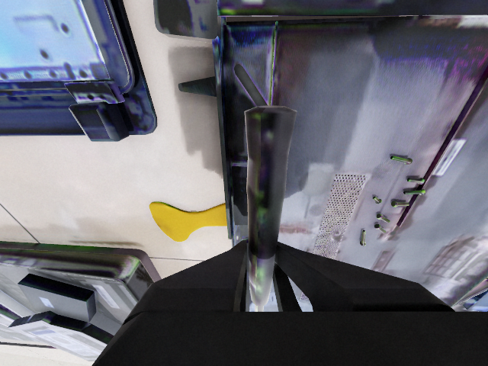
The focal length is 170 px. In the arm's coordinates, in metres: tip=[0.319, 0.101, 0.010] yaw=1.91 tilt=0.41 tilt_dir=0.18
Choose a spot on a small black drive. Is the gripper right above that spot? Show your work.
Small black drive: pixel (44, 289)
Spot straight below the gripper: (258, 213)
Offset right in the picture ~ -0.222 m
Offset up in the picture ~ -0.100 m
Picture right, in the arm's axes = (cos(yaw), sin(yaw)) = (cos(1.91), sin(1.91)) = (-0.333, 0.943)
Picture up, in the arm's axes = (-sin(yaw), cos(yaw)) = (-0.943, -0.333)
Move = offset right * picture right + offset up * picture up = -0.222 * (-0.333, 0.943) + (-0.100) * (-0.943, -0.333) = (0.168, -0.176) m
Target = tip + move = (0.319, 0.101) + (0.168, -0.176) = (0.487, -0.075) m
Distance to move = sqrt(0.168**2 + (-0.176)**2) = 0.243 m
Lined up (within 0.02 m)? 0.243 >= 0.02, so no
